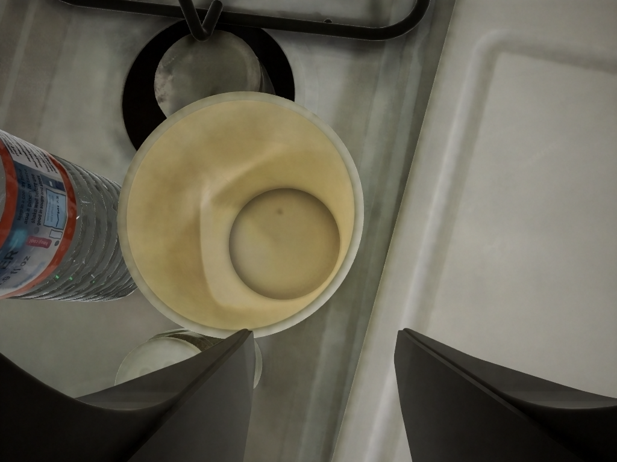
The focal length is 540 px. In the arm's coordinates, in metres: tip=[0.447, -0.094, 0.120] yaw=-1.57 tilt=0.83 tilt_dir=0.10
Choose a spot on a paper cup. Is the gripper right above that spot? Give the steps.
Paper cup: at (212, 251)
Where the gripper would land: (349, 322)
Error right in the picture ≈ -0.067 m
Error up in the picture ≈ 0.036 m
Picture right, in the arm's axes = (cos(yaw), sin(yaw)) = (cos(-1.57), sin(-1.57)) = (0.001, -1.000)
Picture up, in the arm's axes = (-sin(yaw), cos(yaw)) = (1.000, 0.001)
Move = error right · picture right + error up · picture up = -0.067 · (0.001, -1.000) + 0.036 · (1.000, 0.001) = (0.036, 0.067) m
Goal = tip + move = (0.447, -0.094) + (0.036, 0.067) = (0.483, -0.027) m
Length of the move = √(0.036² + 0.067²) = 0.076 m
Lined up (within 0.02 m)? 0.076 ≥ 0.02, so no
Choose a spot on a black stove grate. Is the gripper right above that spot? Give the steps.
Black stove grate: at (145, 8)
Where the gripper would land: (349, 322)
Error right in the picture ≈ -0.115 m
Error up in the picture ≈ 0.178 m
Picture right, in the arm's axes = (cos(yaw), sin(yaw)) = (cos(-1.57), sin(-1.57)) = (0.001, -1.000)
Picture up, in the arm's axes = (-sin(yaw), cos(yaw)) = (1.000, 0.001)
Move = error right · picture right + error up · picture up = -0.115 · (0.001, -1.000) + 0.178 · (1.000, 0.001) = (0.178, 0.115) m
Goal = tip + move = (0.447, -0.094) + (0.178, 0.115) = (0.625, 0.021) m
Length of the move = √(0.178² + 0.115²) = 0.212 m
Lined up (within 0.02 m)? 0.212 ≥ 0.02, so no
